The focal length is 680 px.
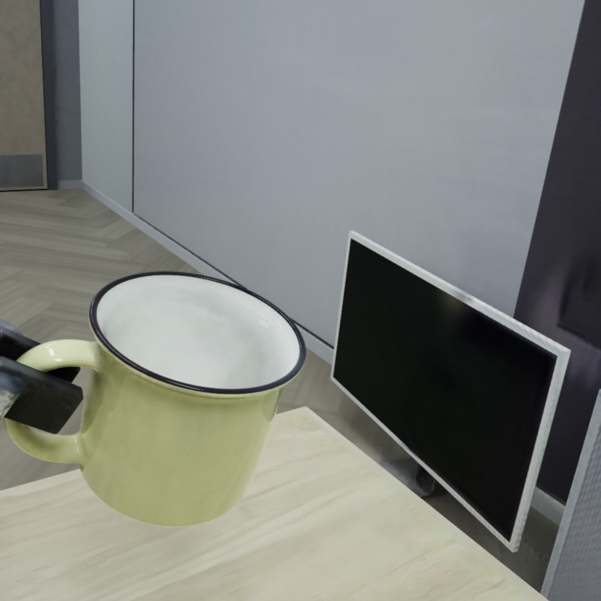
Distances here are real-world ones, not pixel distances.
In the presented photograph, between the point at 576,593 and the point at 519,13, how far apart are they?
1.184m

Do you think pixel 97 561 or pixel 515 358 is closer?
pixel 97 561

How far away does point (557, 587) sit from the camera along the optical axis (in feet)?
4.081

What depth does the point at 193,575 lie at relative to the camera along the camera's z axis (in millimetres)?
425

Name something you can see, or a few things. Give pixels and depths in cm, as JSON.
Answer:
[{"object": "yellow mug", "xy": [151, 382], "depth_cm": 26.8}, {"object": "screen", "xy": [482, 399], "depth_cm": 132.8}]

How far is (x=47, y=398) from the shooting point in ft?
0.895

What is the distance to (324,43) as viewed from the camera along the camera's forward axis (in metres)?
2.071

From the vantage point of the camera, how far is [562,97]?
4.723 ft

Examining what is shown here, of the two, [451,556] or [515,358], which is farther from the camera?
[515,358]

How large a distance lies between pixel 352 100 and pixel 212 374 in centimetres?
176.5

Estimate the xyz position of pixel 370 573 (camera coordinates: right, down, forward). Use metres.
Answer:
(0.045, 0.176, 0.440)

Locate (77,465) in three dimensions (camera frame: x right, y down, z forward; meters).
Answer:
(-0.535, 0.397, 1.643)

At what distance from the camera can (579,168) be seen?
1.428 m

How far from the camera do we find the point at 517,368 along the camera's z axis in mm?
1237

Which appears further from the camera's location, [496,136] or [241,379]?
[496,136]

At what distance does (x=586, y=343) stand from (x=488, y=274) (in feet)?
0.973

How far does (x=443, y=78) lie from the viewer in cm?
170.3

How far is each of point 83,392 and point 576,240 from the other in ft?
4.487
